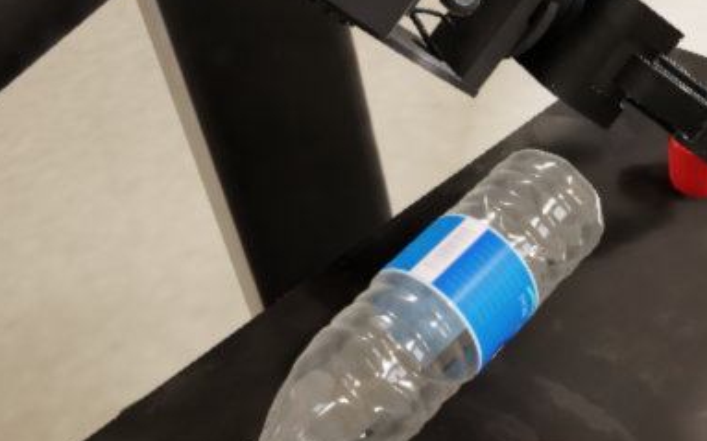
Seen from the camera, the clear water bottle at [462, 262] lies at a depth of 0.480m.
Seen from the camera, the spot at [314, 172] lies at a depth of 0.977m.
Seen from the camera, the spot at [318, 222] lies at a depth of 1.009m.
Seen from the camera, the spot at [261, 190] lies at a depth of 0.965m.
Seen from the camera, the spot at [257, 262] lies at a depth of 1.010m.
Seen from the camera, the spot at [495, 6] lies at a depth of 0.466m.
